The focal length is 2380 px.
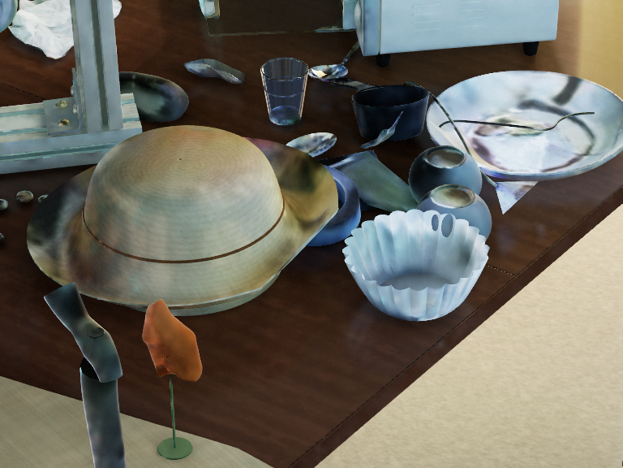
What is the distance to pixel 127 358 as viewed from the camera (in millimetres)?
2244

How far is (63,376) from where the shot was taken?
222.2 cm

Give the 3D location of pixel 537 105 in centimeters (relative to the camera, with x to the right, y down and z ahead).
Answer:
(24.8, -14.1, 261.6)

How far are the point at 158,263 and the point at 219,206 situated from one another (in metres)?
0.08

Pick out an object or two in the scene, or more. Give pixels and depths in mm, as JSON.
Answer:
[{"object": "straw hat", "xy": [182, 192], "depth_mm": 2267}, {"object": "orange flower", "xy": [177, 360], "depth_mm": 2047}, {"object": "clear drinking glass", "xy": [281, 92], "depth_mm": 2570}, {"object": "white fluted container", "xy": [409, 270], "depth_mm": 2354}, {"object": "round candle holder", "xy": [455, 205], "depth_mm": 2358}]

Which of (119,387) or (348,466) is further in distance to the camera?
(348,466)

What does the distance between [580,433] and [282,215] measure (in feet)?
3.83

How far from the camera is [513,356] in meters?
3.54

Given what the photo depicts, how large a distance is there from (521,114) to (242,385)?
0.56 meters

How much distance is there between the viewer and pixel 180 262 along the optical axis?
2264mm

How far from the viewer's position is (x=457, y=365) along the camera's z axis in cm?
352.5

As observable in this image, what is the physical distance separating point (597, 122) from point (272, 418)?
2.006ft

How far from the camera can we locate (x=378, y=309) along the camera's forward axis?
230.4 cm

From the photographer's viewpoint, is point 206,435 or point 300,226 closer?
point 206,435

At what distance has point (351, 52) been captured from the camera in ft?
8.95

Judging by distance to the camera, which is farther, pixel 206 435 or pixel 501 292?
pixel 501 292

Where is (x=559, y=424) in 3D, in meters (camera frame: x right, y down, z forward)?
(0.354, 0.272, 3.399)

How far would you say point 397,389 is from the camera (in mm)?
2215
